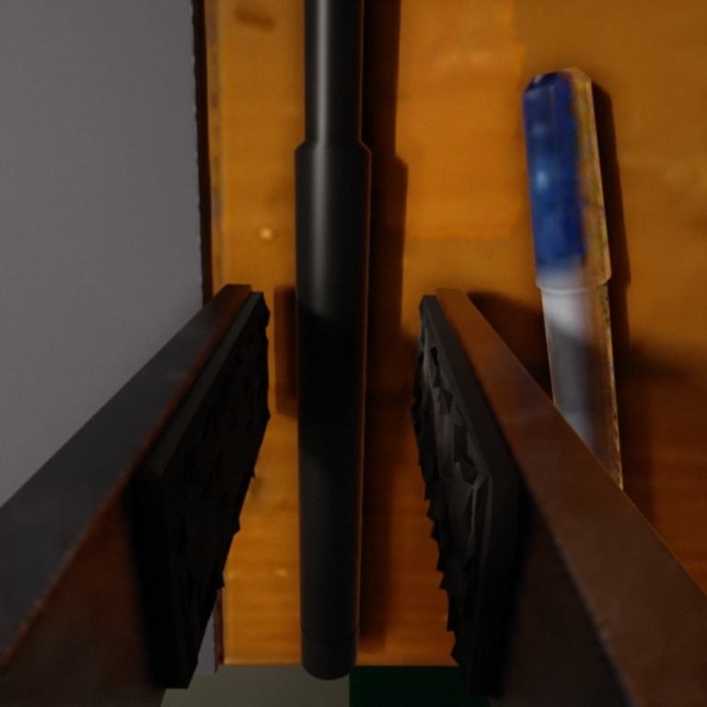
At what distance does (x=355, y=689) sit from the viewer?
24.38 inches

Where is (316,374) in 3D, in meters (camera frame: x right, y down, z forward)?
(-0.006, 0.003, 0.095)

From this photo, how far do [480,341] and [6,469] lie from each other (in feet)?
0.304

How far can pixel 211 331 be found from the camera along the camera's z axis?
7.1cm

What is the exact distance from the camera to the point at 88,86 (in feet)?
0.292

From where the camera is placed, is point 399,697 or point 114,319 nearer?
point 114,319

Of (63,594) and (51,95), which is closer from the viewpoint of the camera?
(63,594)

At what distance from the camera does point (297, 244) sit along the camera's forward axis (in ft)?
0.296

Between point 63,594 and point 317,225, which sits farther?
point 317,225

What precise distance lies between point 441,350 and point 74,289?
6.5cm

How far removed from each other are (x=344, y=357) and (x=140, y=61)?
53 millimetres

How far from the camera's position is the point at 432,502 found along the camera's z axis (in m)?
0.074

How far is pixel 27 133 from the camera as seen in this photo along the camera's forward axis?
0.300ft

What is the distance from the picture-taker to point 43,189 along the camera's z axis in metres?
0.094

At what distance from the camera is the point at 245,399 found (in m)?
0.075

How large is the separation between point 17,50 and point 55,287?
1.39 inches

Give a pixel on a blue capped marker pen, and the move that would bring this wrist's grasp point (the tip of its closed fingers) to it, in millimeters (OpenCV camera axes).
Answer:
(575, 202), offset (33, -22, -10)

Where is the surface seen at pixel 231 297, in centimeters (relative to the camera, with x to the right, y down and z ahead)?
(-1.7, -0.8, 8.5)
